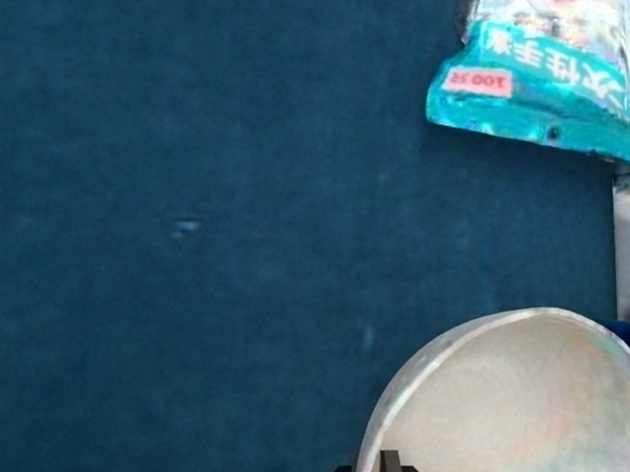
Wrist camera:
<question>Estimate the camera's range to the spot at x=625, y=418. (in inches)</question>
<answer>5.9</answer>
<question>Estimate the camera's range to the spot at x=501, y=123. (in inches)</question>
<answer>9.1</answer>
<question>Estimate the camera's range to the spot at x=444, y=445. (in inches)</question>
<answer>7.1</answer>
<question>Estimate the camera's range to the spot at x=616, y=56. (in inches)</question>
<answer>8.4</answer>
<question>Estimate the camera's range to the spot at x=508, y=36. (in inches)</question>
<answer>8.5</answer>
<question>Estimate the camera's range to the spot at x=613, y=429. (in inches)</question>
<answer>6.1</answer>
